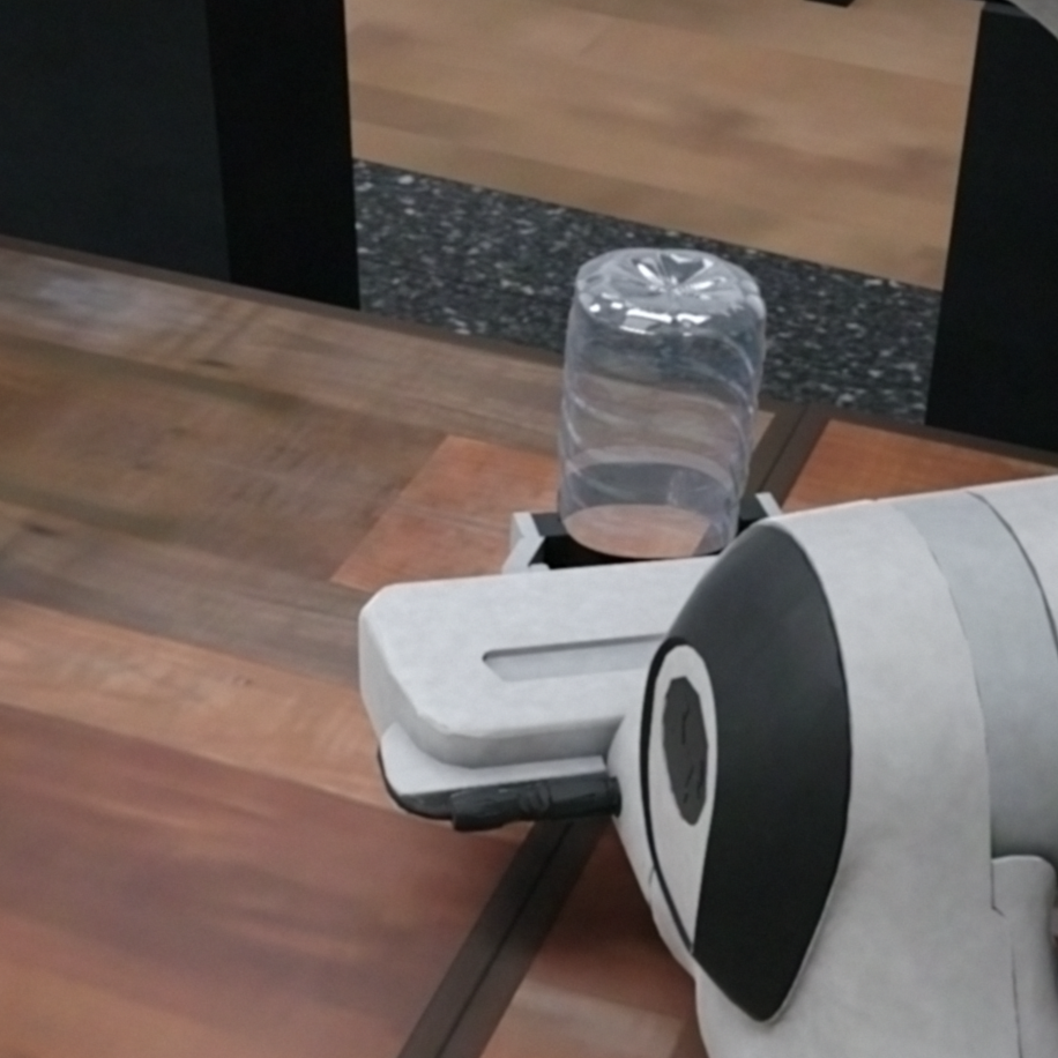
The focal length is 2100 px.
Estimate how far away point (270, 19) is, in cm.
103.8
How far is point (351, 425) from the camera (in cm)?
84.7
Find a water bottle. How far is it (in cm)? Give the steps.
Position in the image: (656, 333)
Edge pixels: (561, 404), (756, 419)
Size in pixels = √((756 - 561)² + (419 - 404)²) = 196 px
Actual size ≈ 5.9 cm
Depth = focal length × actual size / size in pixels = 2100 × 5.9 / 196 = 63.2 cm
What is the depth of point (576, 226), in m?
2.48
